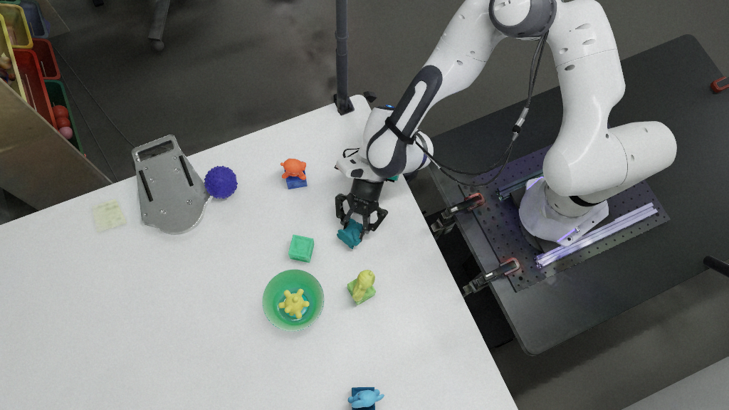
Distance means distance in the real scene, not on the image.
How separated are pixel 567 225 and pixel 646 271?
0.292 metres

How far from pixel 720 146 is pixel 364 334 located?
1085 mm

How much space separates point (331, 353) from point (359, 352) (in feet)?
0.227

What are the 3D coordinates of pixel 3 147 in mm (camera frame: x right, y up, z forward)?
(-1116, 177, 1733)

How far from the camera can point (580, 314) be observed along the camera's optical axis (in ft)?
4.440

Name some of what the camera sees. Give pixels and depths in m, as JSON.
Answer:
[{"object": "grey metal plate", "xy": [168, 182], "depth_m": 1.506}, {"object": "teal toy", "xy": [352, 233], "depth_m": 1.421}, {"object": "yellow toy", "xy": [359, 291], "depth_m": 1.347}, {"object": "purple ball", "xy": [227, 186], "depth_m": 1.457}, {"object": "pale yellow sticky note", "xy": [109, 213], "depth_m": 1.490}, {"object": "light blue toy", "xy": [366, 395], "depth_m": 1.237}]

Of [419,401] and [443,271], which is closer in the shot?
[419,401]

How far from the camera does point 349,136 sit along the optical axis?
5.226ft

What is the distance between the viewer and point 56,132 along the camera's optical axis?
177.6 centimetres

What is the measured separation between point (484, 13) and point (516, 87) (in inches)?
58.58

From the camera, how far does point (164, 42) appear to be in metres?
2.522

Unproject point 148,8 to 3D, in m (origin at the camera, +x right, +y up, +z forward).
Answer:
(-0.993, 0.905, 2.577)

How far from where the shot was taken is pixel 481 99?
249.1 centimetres

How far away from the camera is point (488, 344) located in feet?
6.410

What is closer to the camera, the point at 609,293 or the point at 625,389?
the point at 609,293

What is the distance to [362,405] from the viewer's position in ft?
4.061

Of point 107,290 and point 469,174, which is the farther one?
point 107,290

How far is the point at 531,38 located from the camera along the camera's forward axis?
3.567 ft
